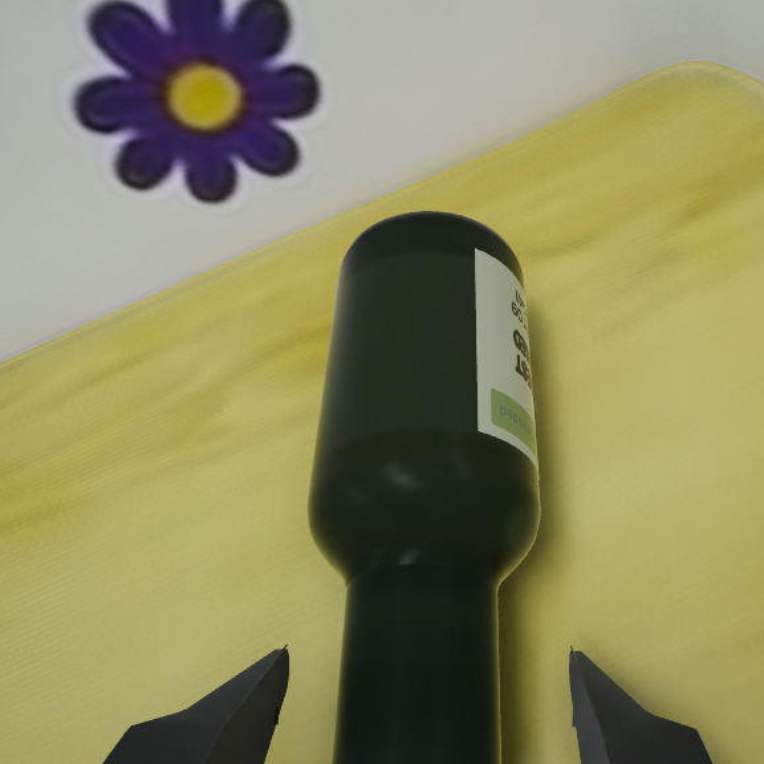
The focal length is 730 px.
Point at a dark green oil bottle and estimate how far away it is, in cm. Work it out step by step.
Position in the image: (415, 525)
Opposite edges: (309, 487), (538, 487)
Size in the image = 538 - 309 = 229 px
Actual size: about 4.3 cm
Distance = focal length * actual size / size in the image = 730 * 4.3 / 229 = 13.7 cm
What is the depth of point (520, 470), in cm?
13.7
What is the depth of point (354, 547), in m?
0.130
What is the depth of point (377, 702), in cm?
11.4
